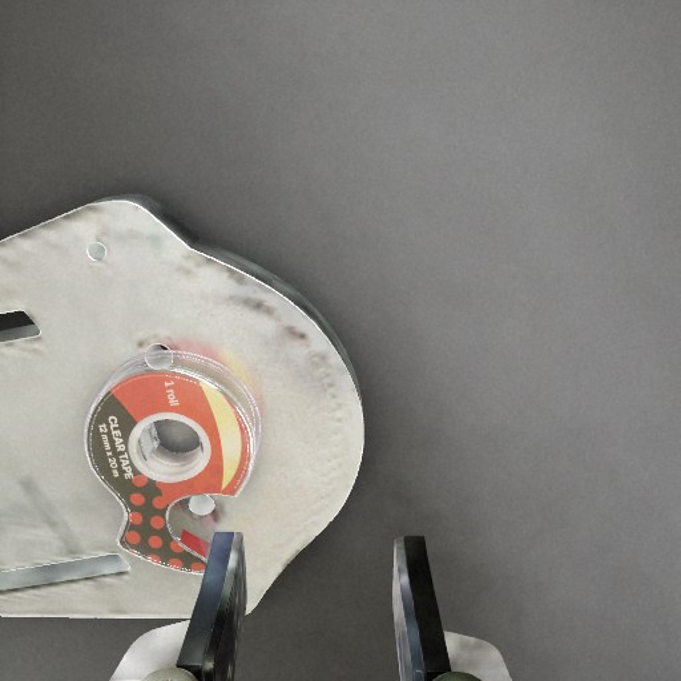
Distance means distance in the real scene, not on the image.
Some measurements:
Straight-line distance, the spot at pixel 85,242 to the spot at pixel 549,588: 26cm.
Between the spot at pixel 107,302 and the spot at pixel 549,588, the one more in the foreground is the spot at pixel 107,302.
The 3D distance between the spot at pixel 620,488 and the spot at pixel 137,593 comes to 22cm.
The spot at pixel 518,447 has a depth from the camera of 28cm.
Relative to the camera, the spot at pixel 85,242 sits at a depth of 22cm.
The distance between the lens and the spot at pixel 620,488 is 28cm.
